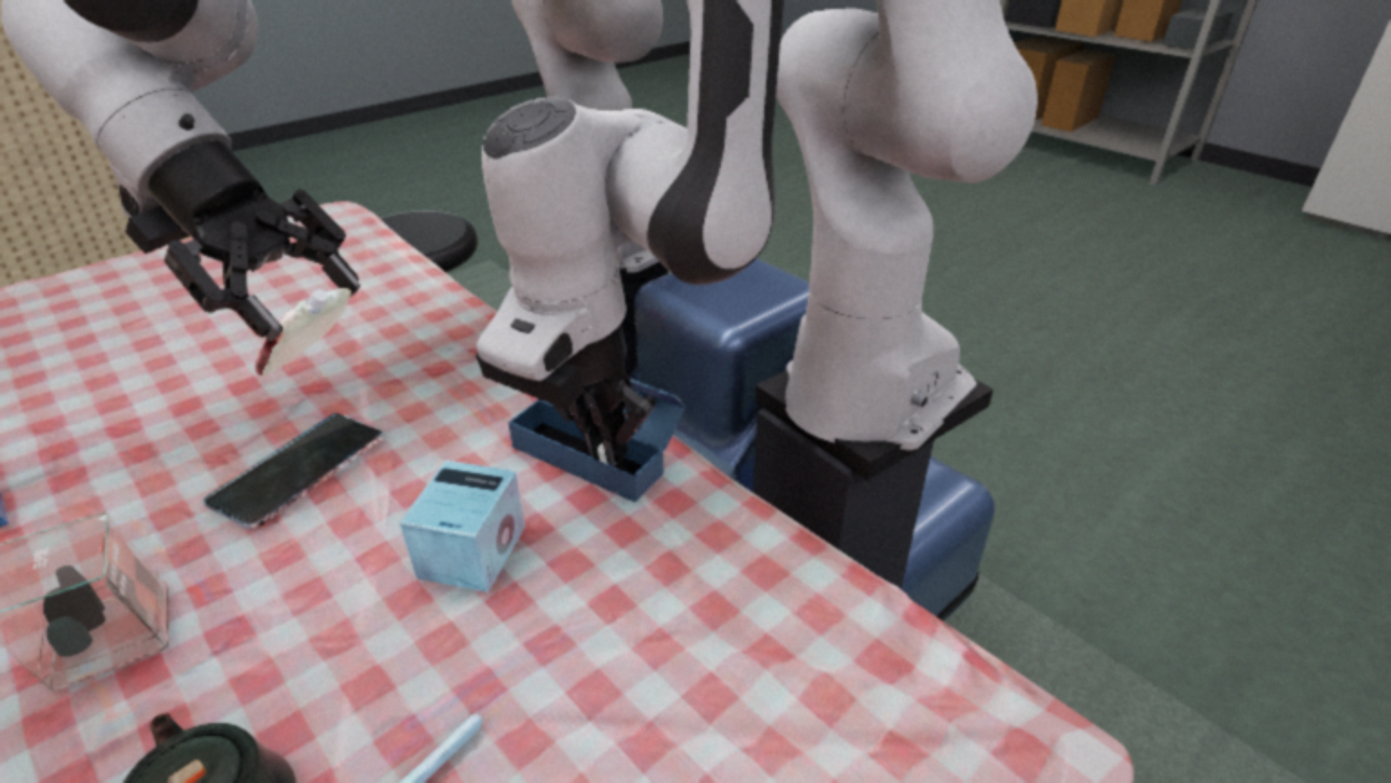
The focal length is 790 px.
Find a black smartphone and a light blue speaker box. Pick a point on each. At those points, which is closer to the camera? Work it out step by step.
Black smartphone: at (241, 499), depth ~ 76.2 cm
Light blue speaker box: at (457, 501), depth ~ 67.0 cm
Depths: 67.0 < 76.2
Answer: light blue speaker box
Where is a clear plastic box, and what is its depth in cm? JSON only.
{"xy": [111, 617], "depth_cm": 59.4}
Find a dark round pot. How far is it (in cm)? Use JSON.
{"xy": [256, 769], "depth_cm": 49.9}
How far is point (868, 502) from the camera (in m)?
0.856
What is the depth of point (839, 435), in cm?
81.4
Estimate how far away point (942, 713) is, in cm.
58.3
